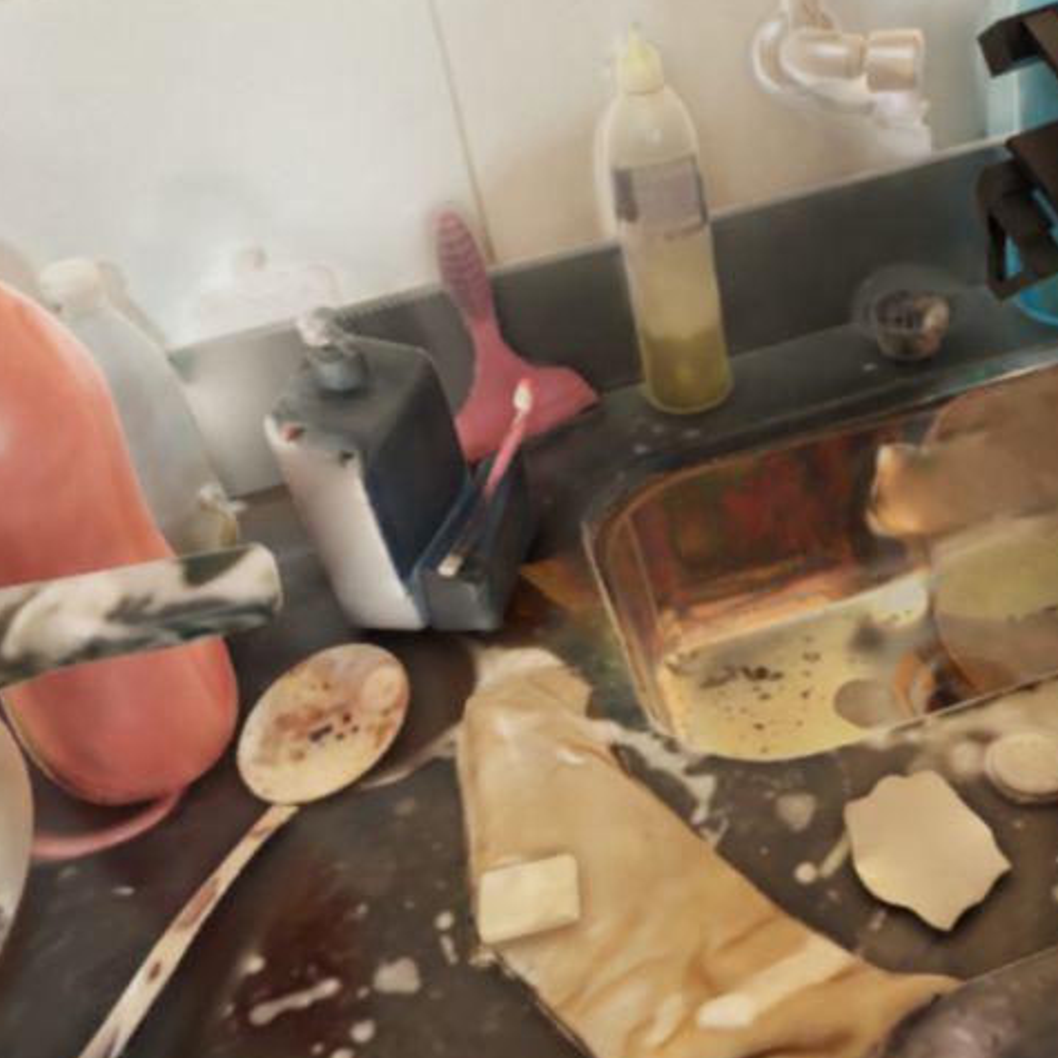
I'm wondering whether the drain strainer is less wide than 8cm. (Y/N) Y
how far is it the tan cloth at (662, 998) to the drain strainer at (905, 310) Roughly 53.3cm in a straight line.
Kindly provide the distance between the spoon at (361, 707) and the black soap dispenser at (402, 455). About 13.9cm.
